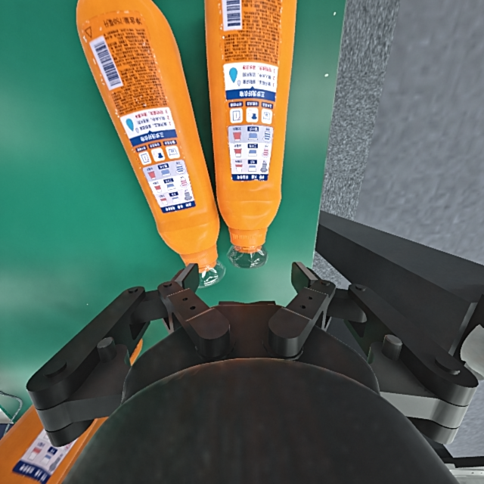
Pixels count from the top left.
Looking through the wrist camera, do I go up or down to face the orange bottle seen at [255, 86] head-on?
Up in the wrist-cam view.
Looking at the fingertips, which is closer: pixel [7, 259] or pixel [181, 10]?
The closer one is pixel [181, 10].
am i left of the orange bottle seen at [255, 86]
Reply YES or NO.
YES
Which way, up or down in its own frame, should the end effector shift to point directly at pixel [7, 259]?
Go down.
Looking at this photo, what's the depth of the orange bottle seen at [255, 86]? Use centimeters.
It's about 15.5 centimeters away.
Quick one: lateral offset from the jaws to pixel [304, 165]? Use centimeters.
9.0 centimeters to the right, approximately.
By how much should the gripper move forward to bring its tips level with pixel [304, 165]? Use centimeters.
Roughly 11.8 centimeters.
